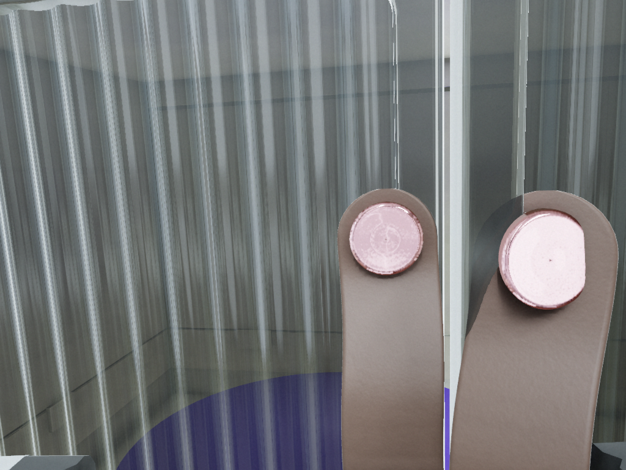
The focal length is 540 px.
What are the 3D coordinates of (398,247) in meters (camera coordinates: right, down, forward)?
(0.017, 0.003, 0.109)

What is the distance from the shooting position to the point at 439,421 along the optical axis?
0.334 ft

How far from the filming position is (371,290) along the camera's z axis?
112 millimetres

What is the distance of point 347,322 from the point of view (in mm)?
111

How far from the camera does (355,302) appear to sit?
11.2cm

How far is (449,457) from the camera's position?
29.7cm

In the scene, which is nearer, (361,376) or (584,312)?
(584,312)

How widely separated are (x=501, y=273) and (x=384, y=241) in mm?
31

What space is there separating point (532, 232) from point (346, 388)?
4.8 centimetres

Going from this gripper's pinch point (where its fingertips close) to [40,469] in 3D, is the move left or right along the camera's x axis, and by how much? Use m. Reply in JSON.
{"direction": "left", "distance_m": 0.044}

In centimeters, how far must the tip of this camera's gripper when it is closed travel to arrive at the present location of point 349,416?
1.8

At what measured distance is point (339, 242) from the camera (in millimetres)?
113

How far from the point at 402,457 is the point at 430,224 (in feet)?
0.151

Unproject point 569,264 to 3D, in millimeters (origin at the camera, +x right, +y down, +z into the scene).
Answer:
(39, 4, 82)

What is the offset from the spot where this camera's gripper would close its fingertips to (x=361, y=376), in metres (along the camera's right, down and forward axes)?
(0.006, -0.013, 0.018)

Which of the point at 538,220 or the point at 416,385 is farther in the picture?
the point at 416,385

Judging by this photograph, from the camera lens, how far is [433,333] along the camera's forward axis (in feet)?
0.349

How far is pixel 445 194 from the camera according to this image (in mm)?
389

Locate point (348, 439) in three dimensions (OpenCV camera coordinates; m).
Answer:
(0.007, 0.040, 0.106)

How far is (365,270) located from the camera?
0.113 meters

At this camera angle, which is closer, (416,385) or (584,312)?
(584,312)
